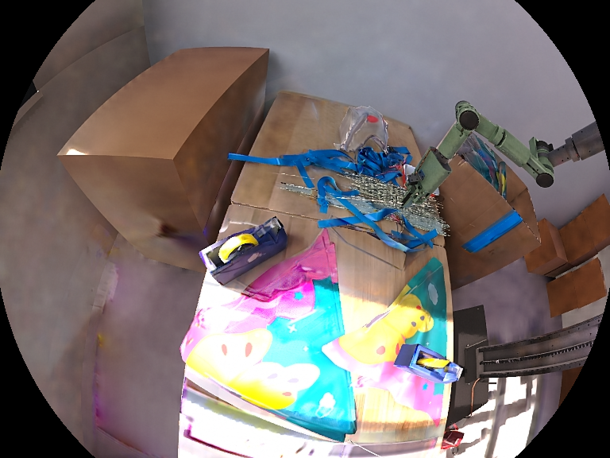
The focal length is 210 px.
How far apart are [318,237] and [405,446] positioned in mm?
703

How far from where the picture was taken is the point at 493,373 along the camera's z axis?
47.4 cm

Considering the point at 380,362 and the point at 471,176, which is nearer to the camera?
the point at 380,362

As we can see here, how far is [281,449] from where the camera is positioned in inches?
12.38

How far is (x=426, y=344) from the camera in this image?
0.499m

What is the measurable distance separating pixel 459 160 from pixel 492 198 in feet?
0.762

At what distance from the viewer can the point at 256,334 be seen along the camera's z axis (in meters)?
0.453

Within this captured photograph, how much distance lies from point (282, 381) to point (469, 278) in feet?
3.982

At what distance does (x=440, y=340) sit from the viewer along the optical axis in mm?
509

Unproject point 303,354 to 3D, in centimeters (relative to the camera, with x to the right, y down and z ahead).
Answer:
(-0.5, 29.7, 44.8)

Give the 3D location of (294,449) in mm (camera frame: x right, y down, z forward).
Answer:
(-26, 532, 319)

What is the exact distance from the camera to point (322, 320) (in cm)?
49.6

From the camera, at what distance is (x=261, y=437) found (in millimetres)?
325

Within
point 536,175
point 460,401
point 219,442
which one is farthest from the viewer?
point 460,401

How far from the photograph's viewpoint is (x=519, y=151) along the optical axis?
1.028 ft

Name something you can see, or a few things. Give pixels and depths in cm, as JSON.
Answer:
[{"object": "crumpled plastic bag", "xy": [375, 128], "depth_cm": 78.0}, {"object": "blue tape dispenser", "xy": [450, 371], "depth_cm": 38.7}]

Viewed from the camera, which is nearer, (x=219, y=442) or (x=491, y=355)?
(x=219, y=442)

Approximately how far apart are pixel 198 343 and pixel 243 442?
0.277 meters
